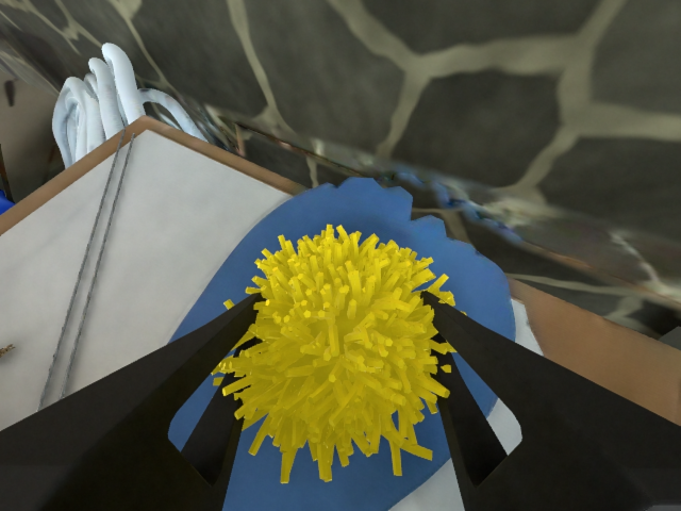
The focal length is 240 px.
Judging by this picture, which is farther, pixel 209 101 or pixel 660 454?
pixel 209 101

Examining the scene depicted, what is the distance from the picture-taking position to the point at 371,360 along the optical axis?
0.255 feet

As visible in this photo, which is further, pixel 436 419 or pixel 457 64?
pixel 457 64

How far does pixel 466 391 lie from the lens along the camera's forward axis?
0.279 feet

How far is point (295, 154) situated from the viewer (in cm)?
40.0

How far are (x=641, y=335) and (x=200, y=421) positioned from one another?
0.855ft

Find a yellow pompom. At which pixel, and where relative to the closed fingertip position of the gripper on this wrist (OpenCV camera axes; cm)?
(322, 343), offset (-0.7, 1.1, -2.3)

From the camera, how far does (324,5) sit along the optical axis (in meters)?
0.210

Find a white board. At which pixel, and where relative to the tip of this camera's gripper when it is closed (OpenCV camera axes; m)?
(130, 317), offset (-0.146, 0.022, 0.054)

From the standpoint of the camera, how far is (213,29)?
0.283 metres

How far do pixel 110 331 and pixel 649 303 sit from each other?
55.3 cm

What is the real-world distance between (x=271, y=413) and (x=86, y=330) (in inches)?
6.76

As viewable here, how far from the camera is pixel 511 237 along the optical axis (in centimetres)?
31.6

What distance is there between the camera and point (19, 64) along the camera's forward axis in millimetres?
697

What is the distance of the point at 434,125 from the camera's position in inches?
9.67

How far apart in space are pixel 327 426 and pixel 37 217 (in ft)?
0.953

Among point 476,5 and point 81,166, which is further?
point 81,166

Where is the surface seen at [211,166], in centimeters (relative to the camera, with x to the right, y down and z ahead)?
(-12.2, -8.4, 22.3)

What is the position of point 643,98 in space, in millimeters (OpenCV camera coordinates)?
(207, -107, 162)
